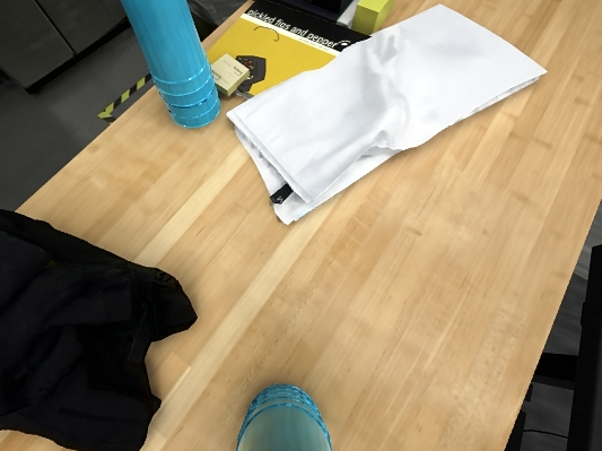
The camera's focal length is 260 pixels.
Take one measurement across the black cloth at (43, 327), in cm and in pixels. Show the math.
True size: about 18.6 cm
Endpoints: (27, 434), (58, 230)
Size in the image = sqrt((58 - 27)^2 + (434 - 230)^2) = 206 px
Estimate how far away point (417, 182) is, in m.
0.332
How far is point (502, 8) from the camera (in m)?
0.429
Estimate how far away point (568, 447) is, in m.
0.304
